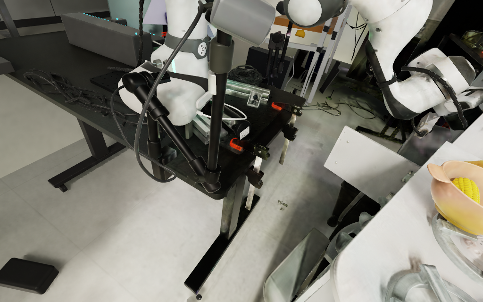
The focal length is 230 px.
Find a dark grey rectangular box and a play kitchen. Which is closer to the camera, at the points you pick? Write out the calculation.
Dark grey rectangular box: at (112, 32), depth ≈ 83.9 cm
Play kitchen: at (473, 249), depth ≈ 31.8 cm
Comparison: 31.8 < 83.9
Closer: play kitchen
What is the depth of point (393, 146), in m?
2.117
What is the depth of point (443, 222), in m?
0.325
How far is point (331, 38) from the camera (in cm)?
203.3
